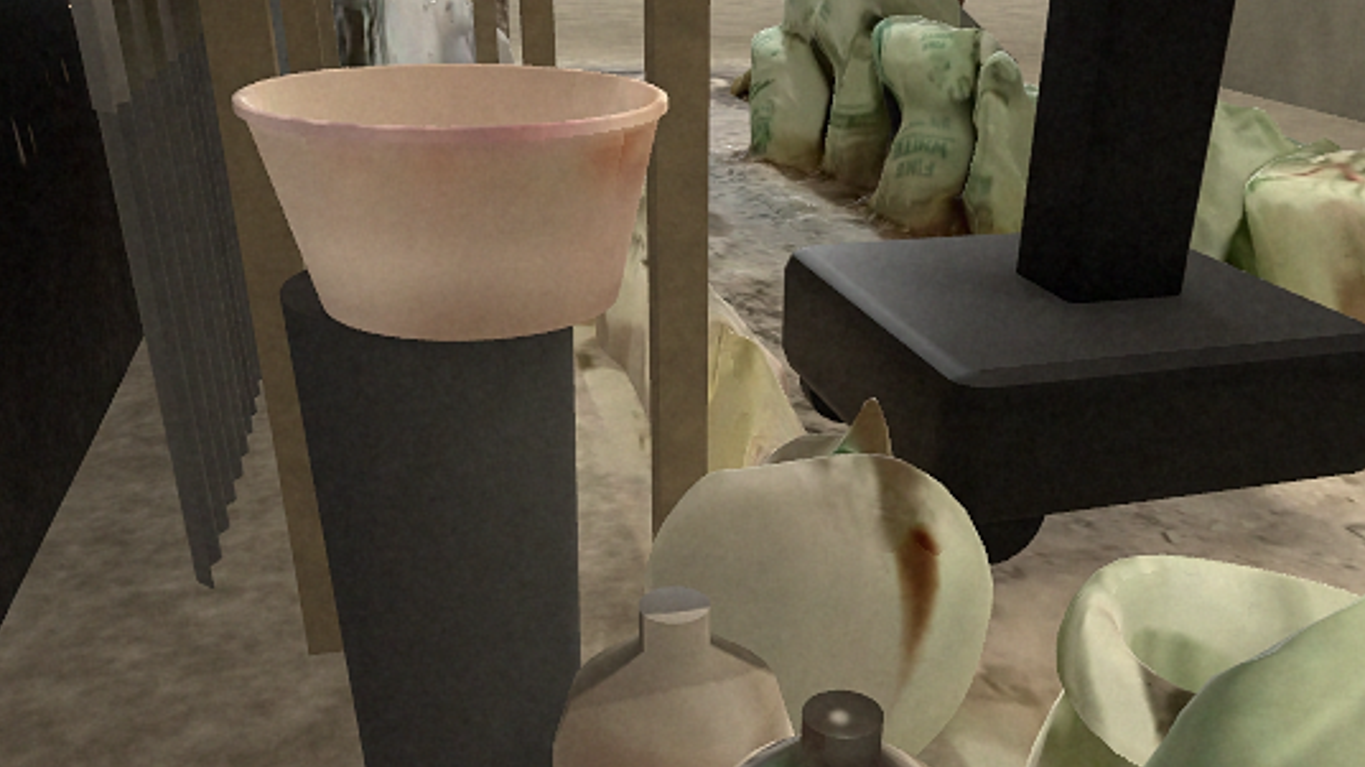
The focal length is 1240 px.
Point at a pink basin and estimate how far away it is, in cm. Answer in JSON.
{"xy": [434, 151], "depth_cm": 68.7}
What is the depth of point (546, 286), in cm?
76.5
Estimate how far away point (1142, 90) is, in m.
1.41
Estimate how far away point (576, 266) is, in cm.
77.3
